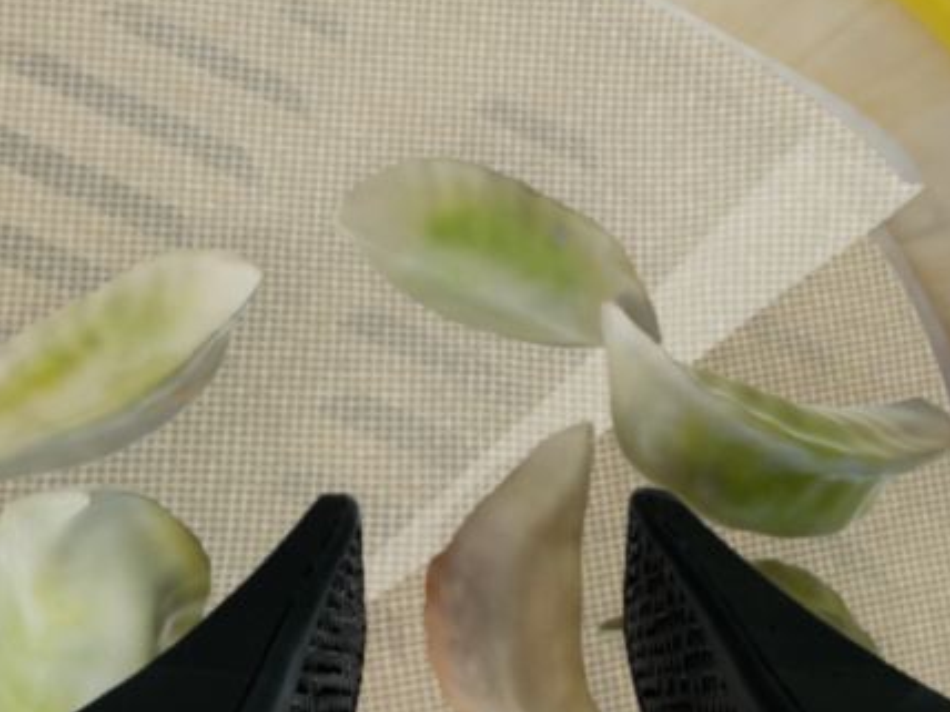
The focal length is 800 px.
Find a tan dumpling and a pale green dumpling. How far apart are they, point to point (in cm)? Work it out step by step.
Tan dumpling: at (478, 613), depth ~ 10.9 cm
Pale green dumpling: at (81, 395), depth ~ 10.2 cm
Gap in the image plane ~ 5.9 cm
Depth gap = 10.9 - 10.2 = 0.7 cm
Straight-line distance = sqrt(gap in the image plane**2 + depth gap**2) = sqrt(5.9**2 + 0.7**2) = 5.9 cm
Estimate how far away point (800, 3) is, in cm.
11.2
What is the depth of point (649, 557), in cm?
9.8
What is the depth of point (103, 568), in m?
0.10
